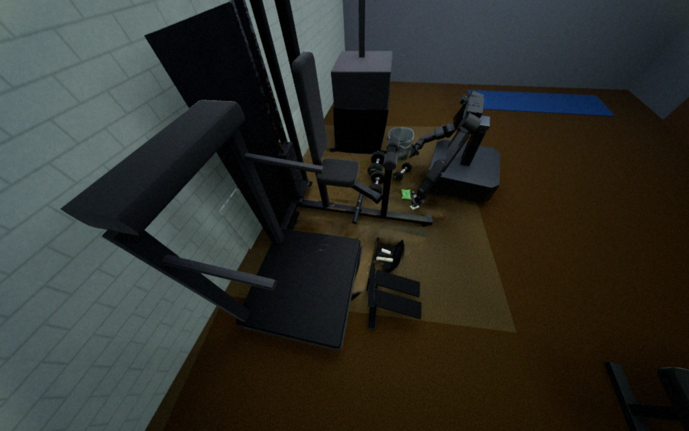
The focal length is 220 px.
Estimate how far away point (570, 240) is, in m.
1.832
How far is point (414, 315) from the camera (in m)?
1.414
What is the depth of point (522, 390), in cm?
127.0
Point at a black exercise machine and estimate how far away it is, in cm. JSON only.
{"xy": [397, 304], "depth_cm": 143.7}
